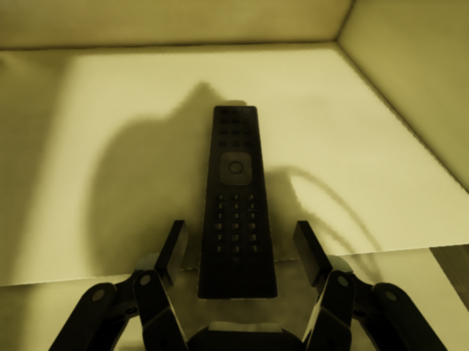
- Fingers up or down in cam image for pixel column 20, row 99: up
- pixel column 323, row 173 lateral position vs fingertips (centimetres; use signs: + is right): 9
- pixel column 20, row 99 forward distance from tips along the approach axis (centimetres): 15
